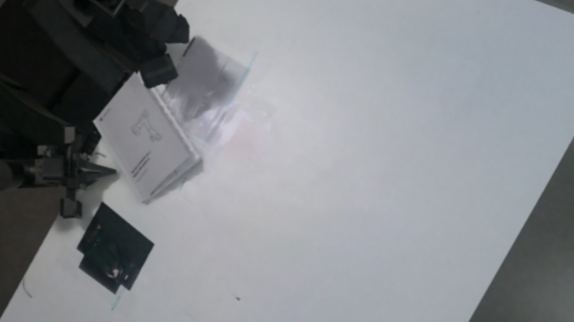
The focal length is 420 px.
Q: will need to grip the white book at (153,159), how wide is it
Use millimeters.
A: Approximately 155 mm.
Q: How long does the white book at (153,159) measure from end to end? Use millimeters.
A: Approximately 221 mm.
